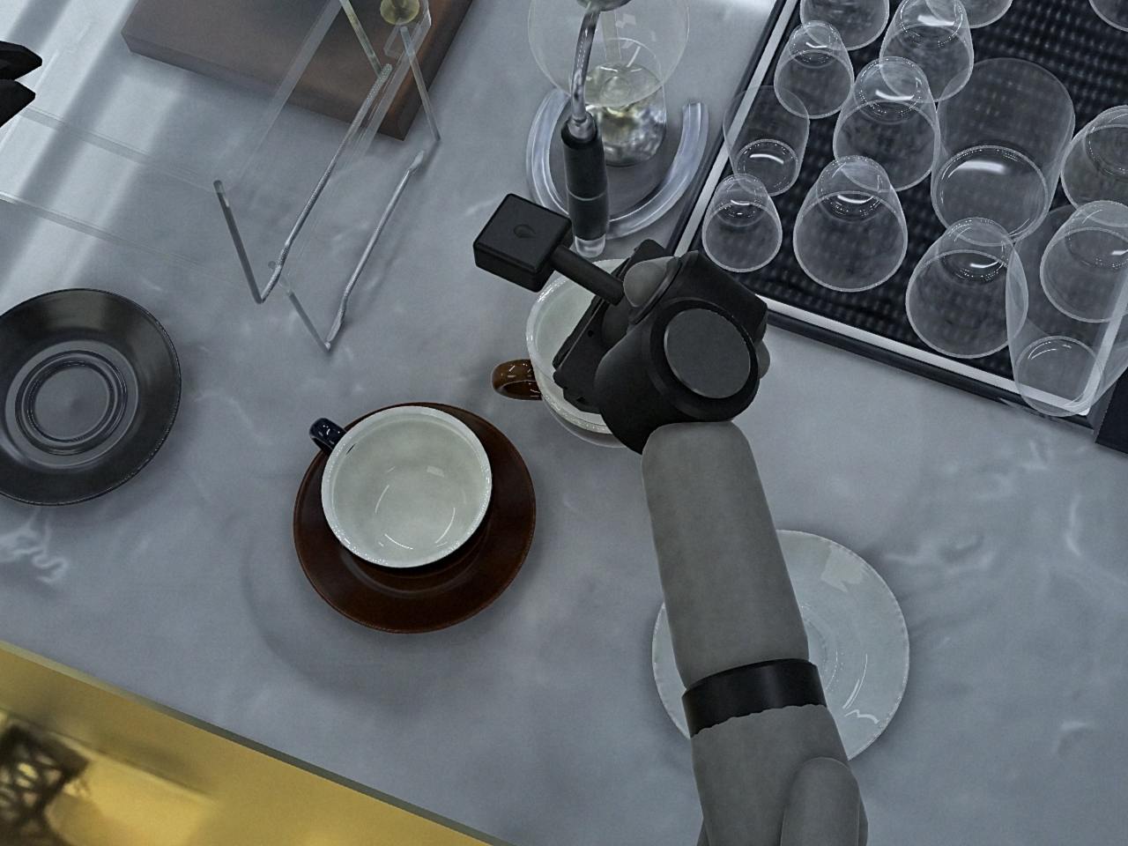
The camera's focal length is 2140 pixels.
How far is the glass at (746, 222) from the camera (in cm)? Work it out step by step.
Physical size ≈ 5.0 cm
Edge pixels: (703, 222), (780, 222)
Size in the image = 780 − 703 = 77 px
Distance from the camera = focal length × physical size / size in the image = 2140 × 5.0 / 77 = 139.0 cm
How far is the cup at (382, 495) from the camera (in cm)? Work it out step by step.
Physical size ≈ 10.6 cm
Edge pixels: (322, 504), (494, 481)
Size in the image = √((494 − 322)² + (504 − 481)²) = 174 px
Distance from the camera = focal length × physical size / size in the image = 2140 × 10.6 / 174 = 130.4 cm
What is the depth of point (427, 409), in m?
1.32
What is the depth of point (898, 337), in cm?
137.8
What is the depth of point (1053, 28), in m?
1.45
